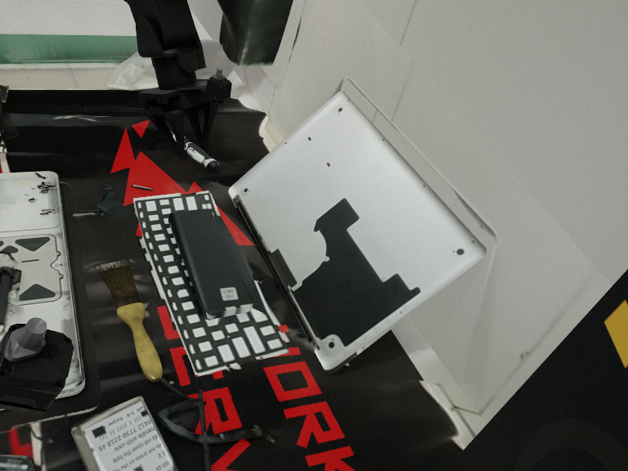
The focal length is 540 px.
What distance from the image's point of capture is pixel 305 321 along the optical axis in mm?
648

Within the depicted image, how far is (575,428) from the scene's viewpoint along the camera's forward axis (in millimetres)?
336

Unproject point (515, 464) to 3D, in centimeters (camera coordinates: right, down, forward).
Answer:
(14.6, 16.5, 39.0)

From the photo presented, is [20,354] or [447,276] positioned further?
[447,276]

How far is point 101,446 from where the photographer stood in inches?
19.04

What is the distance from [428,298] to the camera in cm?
58.5

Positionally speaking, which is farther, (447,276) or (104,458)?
(447,276)

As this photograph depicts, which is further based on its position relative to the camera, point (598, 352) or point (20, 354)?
point (598, 352)

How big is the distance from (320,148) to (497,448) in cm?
45.8

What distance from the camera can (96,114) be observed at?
864 mm

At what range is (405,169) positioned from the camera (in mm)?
666

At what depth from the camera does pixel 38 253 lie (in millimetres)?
618

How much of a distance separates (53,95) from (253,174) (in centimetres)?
37.0

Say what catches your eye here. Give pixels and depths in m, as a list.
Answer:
- green rectangular strip (65, 46): 0.979 m
- dark grey power bank (230, 295): 0.639 m
- silver laptop bottom cover (342, 241): 0.673 m

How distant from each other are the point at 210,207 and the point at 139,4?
0.959 ft

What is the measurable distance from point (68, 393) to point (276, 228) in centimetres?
32.8

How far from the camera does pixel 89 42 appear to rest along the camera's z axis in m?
1.009

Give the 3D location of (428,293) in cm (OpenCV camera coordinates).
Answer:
(12.5, 6.4, 58.9)
